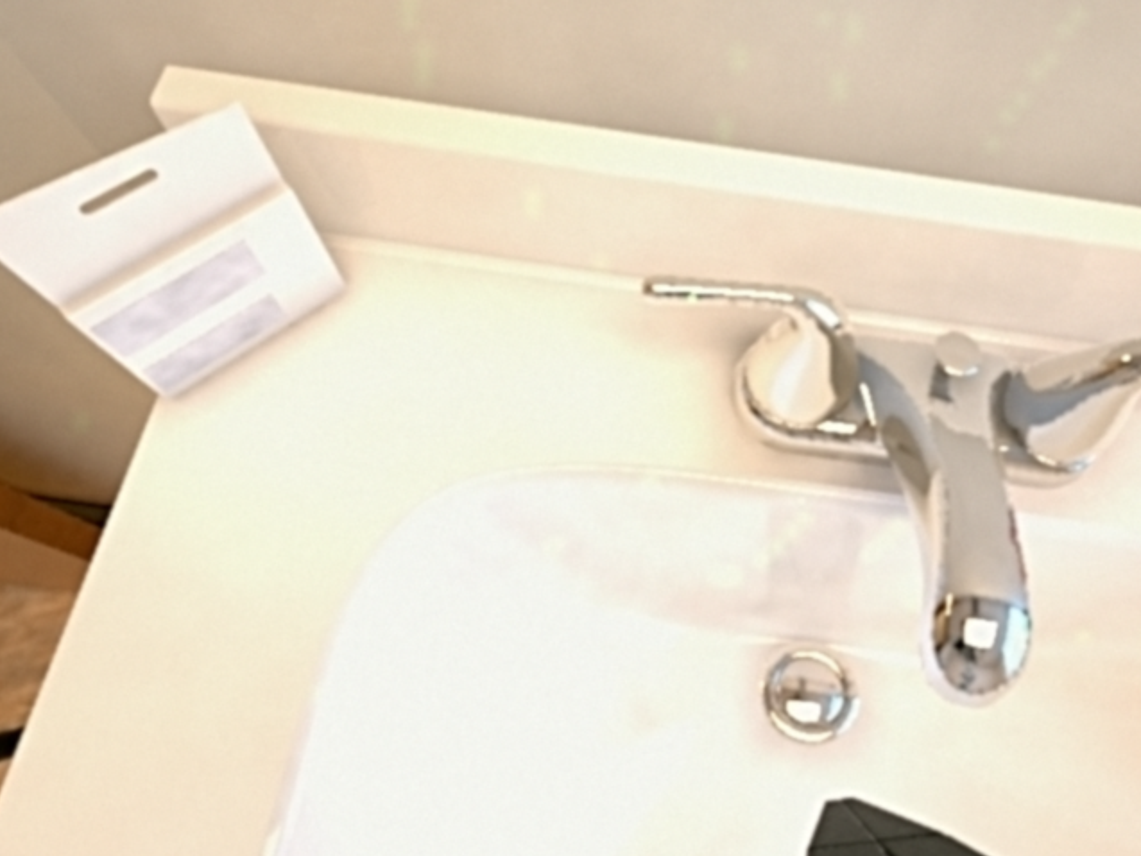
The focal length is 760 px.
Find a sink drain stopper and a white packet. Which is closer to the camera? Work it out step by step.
Sink drain stopper: at (819, 681), depth ≈ 40.2 cm
White packet: at (231, 271), depth ≈ 26.7 cm
Compare the depths: 26.7 < 40.2
Closer: white packet
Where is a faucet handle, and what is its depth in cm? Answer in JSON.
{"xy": [1086, 414], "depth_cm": 26.7}
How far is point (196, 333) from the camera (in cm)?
27.7
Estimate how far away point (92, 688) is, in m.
0.255
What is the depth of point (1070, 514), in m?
0.299
